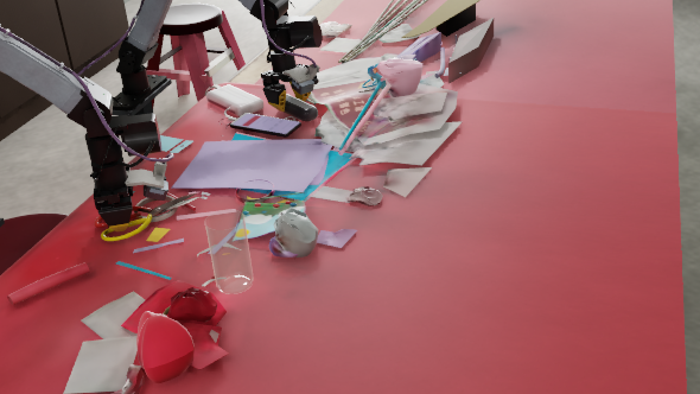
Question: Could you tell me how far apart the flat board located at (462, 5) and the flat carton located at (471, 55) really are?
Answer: Approximately 1.2 ft

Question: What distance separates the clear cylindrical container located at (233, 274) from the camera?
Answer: Approximately 4.9 ft

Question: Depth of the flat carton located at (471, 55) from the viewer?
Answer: Approximately 7.5 ft

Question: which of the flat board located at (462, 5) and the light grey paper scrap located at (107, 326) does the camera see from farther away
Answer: The flat board

